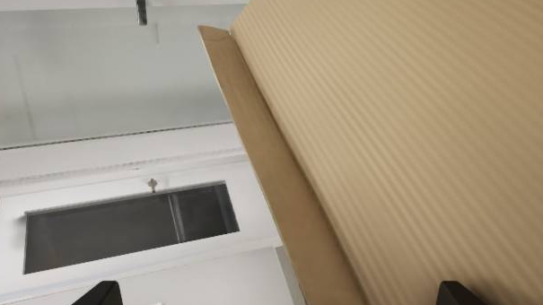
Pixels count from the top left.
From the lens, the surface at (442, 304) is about 11.1 centimetres away.
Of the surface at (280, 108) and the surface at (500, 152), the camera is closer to the surface at (500, 152).
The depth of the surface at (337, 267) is 14.4 centimetres.
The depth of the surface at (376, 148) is 15.6 centimetres.
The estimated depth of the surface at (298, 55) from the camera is 21.0 centimetres.
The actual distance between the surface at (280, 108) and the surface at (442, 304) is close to 12.0 centimetres.
